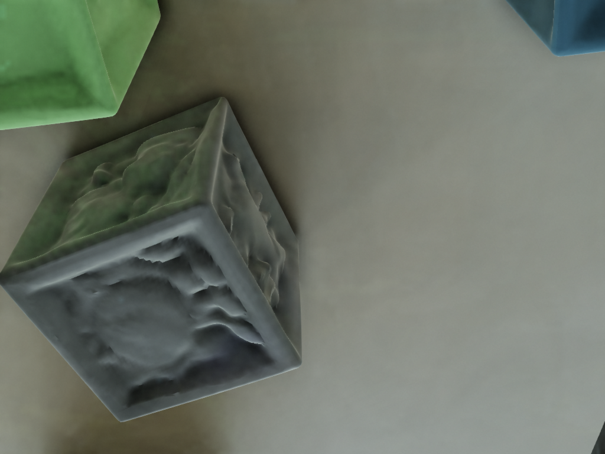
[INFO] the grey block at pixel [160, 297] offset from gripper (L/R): Left 32 mm.
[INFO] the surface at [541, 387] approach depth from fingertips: 102 mm.
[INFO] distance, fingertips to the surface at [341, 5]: 107 mm.
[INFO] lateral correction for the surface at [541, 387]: Right.
